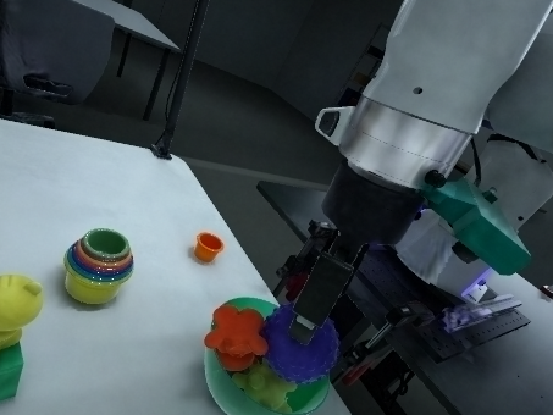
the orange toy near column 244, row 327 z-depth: 14 inches
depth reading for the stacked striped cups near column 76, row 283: 15 inches
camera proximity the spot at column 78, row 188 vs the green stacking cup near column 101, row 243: the green stacking cup near column 101, row 243
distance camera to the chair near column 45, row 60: 52 inches
